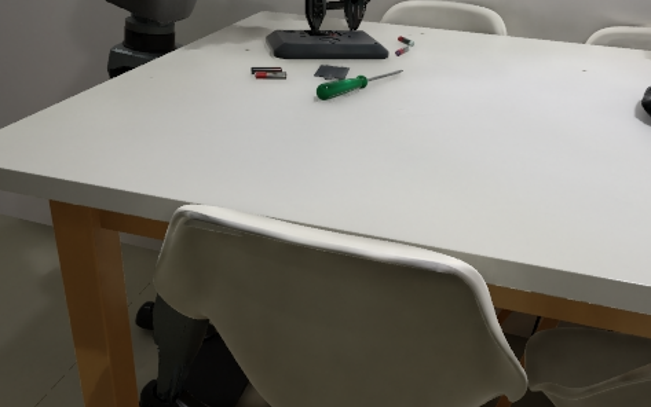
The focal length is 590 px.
Q1. Tell which is farther away: the chair at pixel (420, 329) or the green handled screwdriver at pixel (322, 94).
A1. green handled screwdriver

Q2. Work out which of the point at (258, 191) and the point at (54, 132) is closer to the camera.
A2. point at (258, 191)

Q3. Identify the one closer to the camera: the point at (343, 194) or the point at (81, 128).
A3. point at (343, 194)

Q4. Depth reading at the point at (457, 289)? [cm] Just the number.
A4. 47.1

Q5. Guess how far the point at (438, 245) is from the lens. [cm] Just the number.
A5. 45.3

